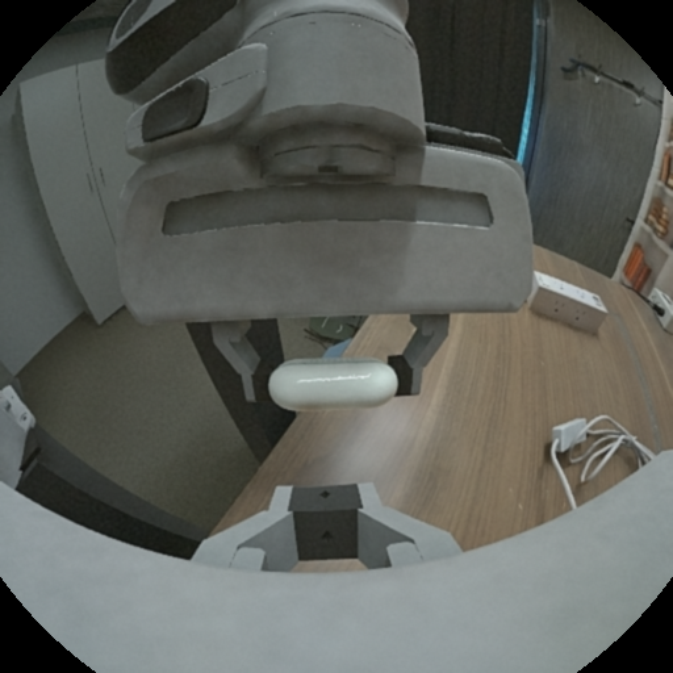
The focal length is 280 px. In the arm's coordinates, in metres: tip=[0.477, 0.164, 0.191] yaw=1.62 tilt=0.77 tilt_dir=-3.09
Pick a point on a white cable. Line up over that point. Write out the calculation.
White cable: pixel (628, 440)
Spot straight below the gripper: (332, 540)
Offset right in the image: about 0.335 m
Offset up in the image: about 0.012 m
Image right, in the arm's axes = (cos(yaw), sin(yaw)) = (cos(1.62), sin(1.62)) = (-0.049, 0.999)
Image up, in the arm's axes = (-sin(yaw), cos(yaw)) = (-0.999, -0.049)
Move = offset right * image right + offset up * image up = 0.335 * (-0.049, 0.999) + 0.012 * (-0.999, -0.049) = (-0.028, 0.334) m
New position = tip + move = (0.477, 0.164) + (-0.028, 0.334) = (0.449, 0.498) m
Length of the move = sqrt((-0.028)^2 + 0.334^2) = 0.335 m
Lined up before the move (within 0.02 m)? 0.335 >= 0.02, so no
